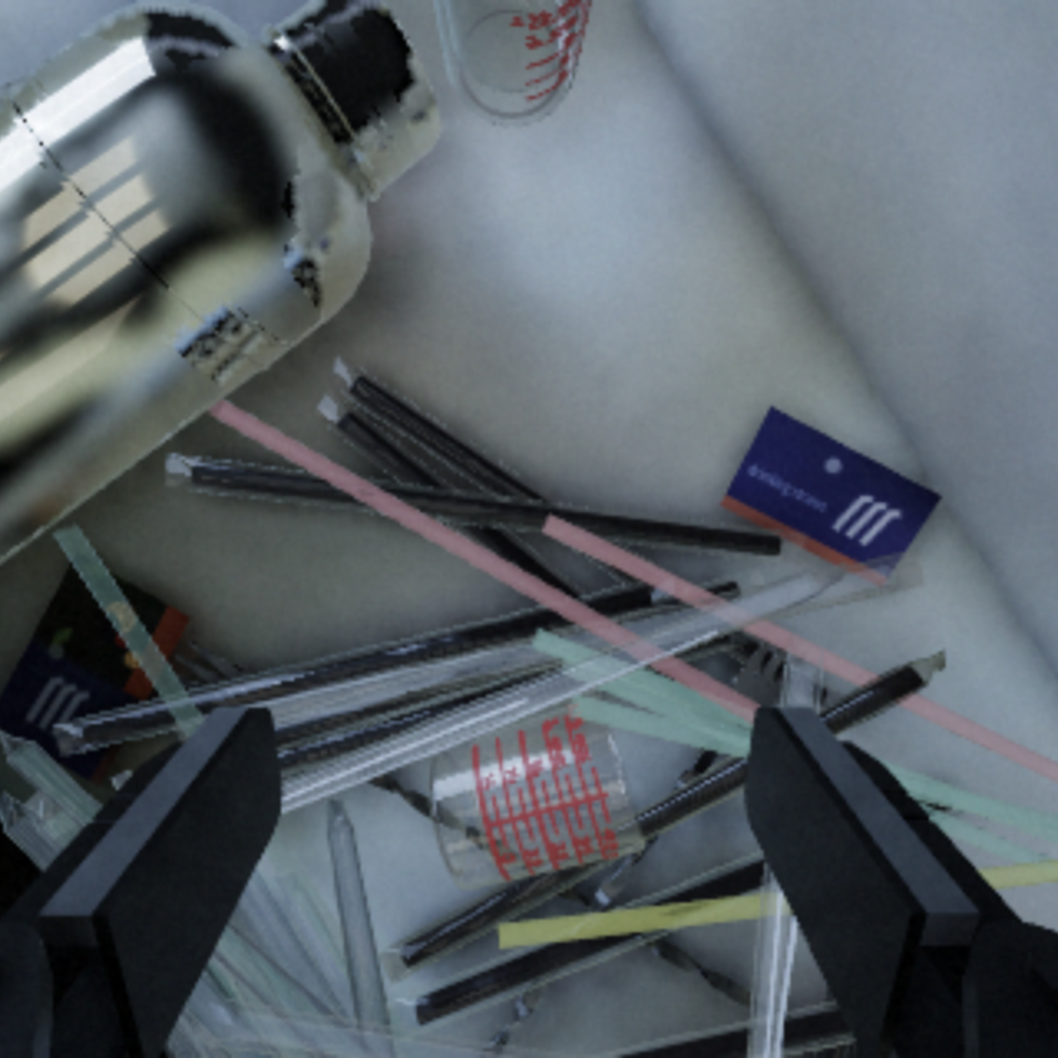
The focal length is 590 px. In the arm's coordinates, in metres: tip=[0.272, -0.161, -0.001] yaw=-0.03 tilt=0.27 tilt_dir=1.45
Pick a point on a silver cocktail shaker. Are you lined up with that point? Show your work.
Silver cocktail shaker: pixel (47, 385)
Where the gripper would land: (509, 639)
Offset right in the image ≈ -0.098 m
Offset up in the image ≈ 0.065 m
Image right, in the arm's axes = (cos(yaw), sin(yaw)) = (cos(-0.03), sin(-0.03)) = (1.000, -0.030)
Image up, in the arm's axes = (-sin(yaw), cos(yaw)) = (0.030, 1.000)
Move = offset right × image right + offset up × image up = -0.098 × (1.000, -0.030) + 0.065 × (0.030, 1.000) = (-0.096, 0.068) m
New position = tip + move = (0.272, -0.161) + (-0.096, 0.068) = (0.176, -0.093) m
Length of the move = √((-0.096)² + 0.068²) = 0.118 m
Lined up (within 0.02 m)? 0.118 ≥ 0.02, so no
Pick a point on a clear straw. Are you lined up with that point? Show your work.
Clear straw: pixel (510, 705)
Where the gripper would land: (509, 639)
Offset right in the image ≈ 0.000 m
Offset up in the image ≈ -0.015 m
Image right, in the arm's axes = (cos(yaw), sin(yaw)) = (cos(-0.03), sin(-0.03)) = (1.000, -0.030)
Image up, in the arm's axes = (-sin(yaw), cos(yaw)) = (0.030, 1.000)
Move = offset right × image right + offset up × image up = 0.000 × (1.000, -0.030) + (-0.015) × (0.030, 1.000) = (0.000, -0.015) m
New position = tip + move = (0.272, -0.161) + (0.000, -0.015) = (0.272, -0.176) m
Length of the move = √(0.000² + (-0.015)²) = 0.015 m
Lined up (within 0.02 m)? 0.015 < 0.02, so yes
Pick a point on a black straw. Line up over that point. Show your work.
Black straw: pixel (401, 461)
Where the gripper would land: (509, 639)
Offset right in the image ≈ -0.033 m
Offset up in the image ≈ 0.053 m
Image right, in the arm's axes = (cos(yaw), sin(yaw)) = (cos(-0.03), sin(-0.03)) = (1.000, -0.030)
Image up, in the arm's axes = (-sin(yaw), cos(yaw)) = (0.030, 1.000)
Move = offset right × image right + offset up × image up = -0.033 × (1.000, -0.030) + 0.053 × (0.030, 1.000) = (-0.031, 0.054) m
New position = tip + move = (0.272, -0.161) + (-0.031, 0.054) = (0.241, -0.107) m
Length of the move = √((-0.031)² + 0.054²) = 0.062 m
Already lined up (within 0.02 m)? 0.062 ≥ 0.02, so no
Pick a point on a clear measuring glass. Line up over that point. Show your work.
Clear measuring glass: pixel (477, 795)
Where the gripper would land: (509, 639)
Offset right in the image ≈ -0.008 m
Offset up in the image ≈ -0.035 m
Image right, in the arm's axes = (cos(yaw), sin(yaw)) = (cos(-0.03), sin(-0.03)) = (1.000, -0.030)
Image up, in the arm's axes = (-sin(yaw), cos(yaw)) = (0.030, 1.000)
Move = offset right × image right + offset up × image up = -0.008 × (1.000, -0.030) + (-0.035) × (0.030, 1.000) = (-0.009, -0.035) m
New position = tip + move = (0.272, -0.161) + (-0.009, -0.035) = (0.263, -0.196) m
Length of the move = √((-0.009)² + (-0.035)²) = 0.036 m
Already lined up (within 0.02 m)? 0.036 ≥ 0.02, so no
